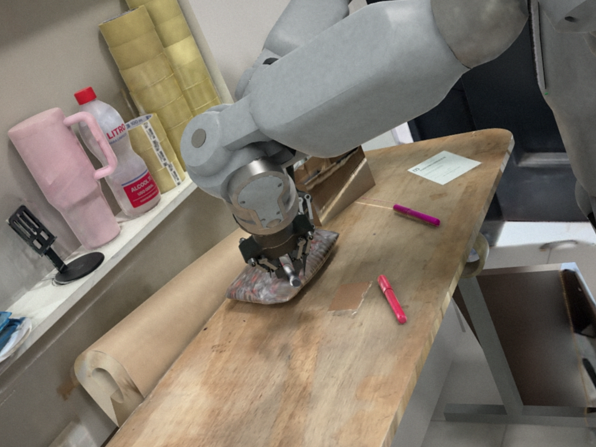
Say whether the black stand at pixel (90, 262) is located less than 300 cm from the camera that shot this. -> yes
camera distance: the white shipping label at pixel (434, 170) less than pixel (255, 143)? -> no
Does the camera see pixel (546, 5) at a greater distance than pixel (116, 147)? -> no
